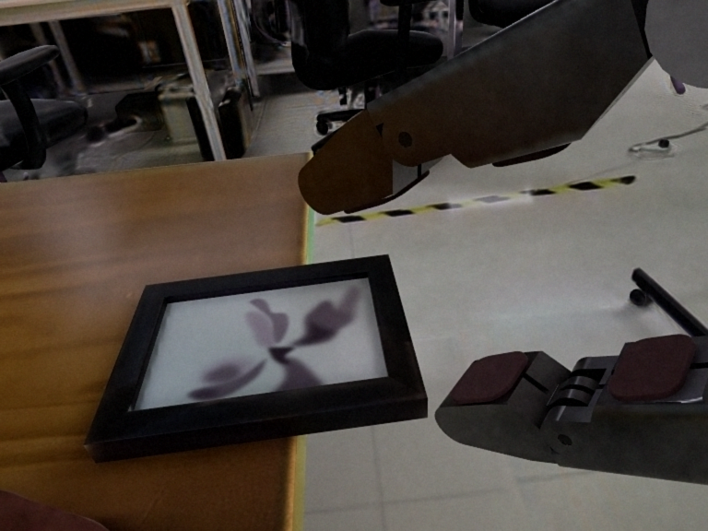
point (286, 309) observed depth - 0.291 m
point (509, 436) observed depth - 0.194 m
point (111, 229) observed depth - 0.407 m
point (401, 343) observed depth - 0.254 m
point (166, 508) observed depth - 0.210 m
point (104, 512) observed depth - 0.211 m
point (605, 22) distance from viewpoint - 0.102 m
point (104, 512) ↔ point (509, 436) distance - 0.172 m
